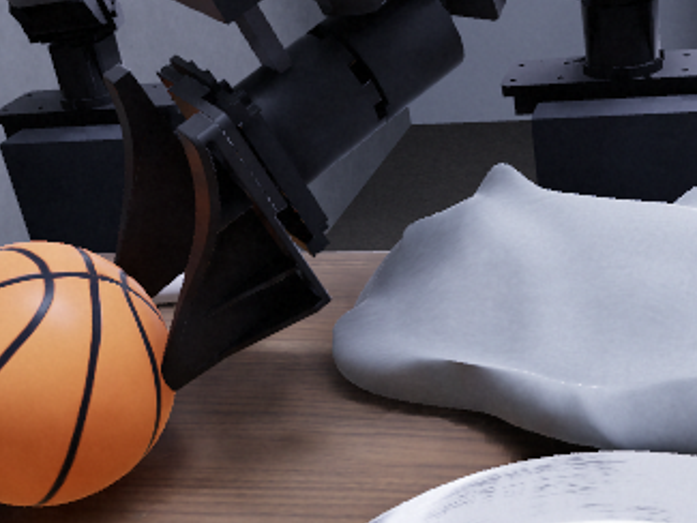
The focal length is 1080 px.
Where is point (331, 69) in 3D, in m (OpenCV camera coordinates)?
(-0.008, -0.086, 0.486)

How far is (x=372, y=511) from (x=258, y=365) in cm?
14.6

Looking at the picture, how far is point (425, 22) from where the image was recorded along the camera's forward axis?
19.47 inches

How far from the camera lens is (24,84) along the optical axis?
1.728 m

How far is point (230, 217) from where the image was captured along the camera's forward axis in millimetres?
448

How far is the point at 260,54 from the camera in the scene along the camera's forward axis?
0.492 meters

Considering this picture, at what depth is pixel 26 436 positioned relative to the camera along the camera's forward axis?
44.3cm

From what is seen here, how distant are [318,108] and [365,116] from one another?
0.081 feet

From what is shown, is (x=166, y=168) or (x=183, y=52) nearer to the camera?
(x=166, y=168)

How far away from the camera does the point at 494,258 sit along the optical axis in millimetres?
517

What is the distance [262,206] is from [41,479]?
144mm

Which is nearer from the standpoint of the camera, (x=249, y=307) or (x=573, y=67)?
(x=249, y=307)

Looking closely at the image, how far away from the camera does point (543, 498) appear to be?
42.7 centimetres

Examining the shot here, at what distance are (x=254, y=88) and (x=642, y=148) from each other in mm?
446

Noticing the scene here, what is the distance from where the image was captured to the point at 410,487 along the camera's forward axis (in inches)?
18.41

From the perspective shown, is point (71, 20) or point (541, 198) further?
point (71, 20)

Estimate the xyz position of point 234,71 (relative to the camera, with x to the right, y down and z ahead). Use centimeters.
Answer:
(-24.7, -41.4, 237.2)
